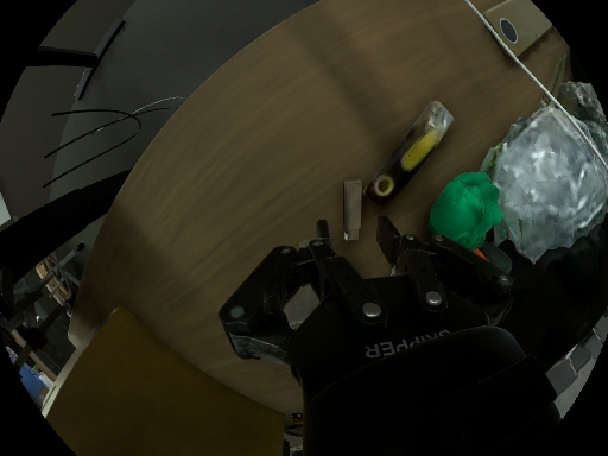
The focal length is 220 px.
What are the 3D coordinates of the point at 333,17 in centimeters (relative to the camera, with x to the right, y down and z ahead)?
(2.3, -16.6, 11.7)

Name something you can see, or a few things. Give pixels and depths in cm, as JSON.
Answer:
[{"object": "memory stick", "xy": [354, 200], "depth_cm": 17.7}]

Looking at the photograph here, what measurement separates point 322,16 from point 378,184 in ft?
0.483

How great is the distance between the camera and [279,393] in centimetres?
35.4

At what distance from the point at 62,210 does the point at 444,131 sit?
63.2 centimetres

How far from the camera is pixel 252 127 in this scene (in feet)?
0.524

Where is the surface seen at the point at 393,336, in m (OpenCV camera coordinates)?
(0.030, 0.037, 0.065)

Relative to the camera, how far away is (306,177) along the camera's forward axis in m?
0.177

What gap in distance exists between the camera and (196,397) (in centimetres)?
27.8

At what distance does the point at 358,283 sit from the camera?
82 millimetres

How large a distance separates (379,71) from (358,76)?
0.019 m

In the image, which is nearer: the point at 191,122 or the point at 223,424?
the point at 191,122

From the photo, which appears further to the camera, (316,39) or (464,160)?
(464,160)

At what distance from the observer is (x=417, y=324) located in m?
0.068

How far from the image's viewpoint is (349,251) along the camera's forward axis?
206 millimetres

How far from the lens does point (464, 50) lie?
0.383 feet

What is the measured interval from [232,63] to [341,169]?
0.414 feet
